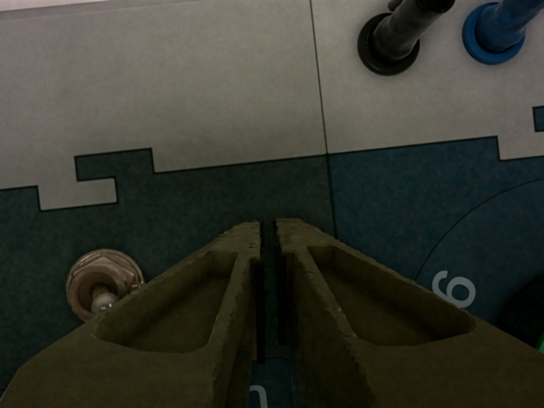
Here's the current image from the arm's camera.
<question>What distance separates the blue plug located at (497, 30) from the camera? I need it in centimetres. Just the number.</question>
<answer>12.1</answer>
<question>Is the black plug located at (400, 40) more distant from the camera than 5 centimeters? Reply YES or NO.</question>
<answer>YES</answer>
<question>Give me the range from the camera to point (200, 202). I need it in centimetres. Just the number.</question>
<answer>12.9</answer>
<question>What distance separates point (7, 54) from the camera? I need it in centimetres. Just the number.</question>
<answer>12.7</answer>
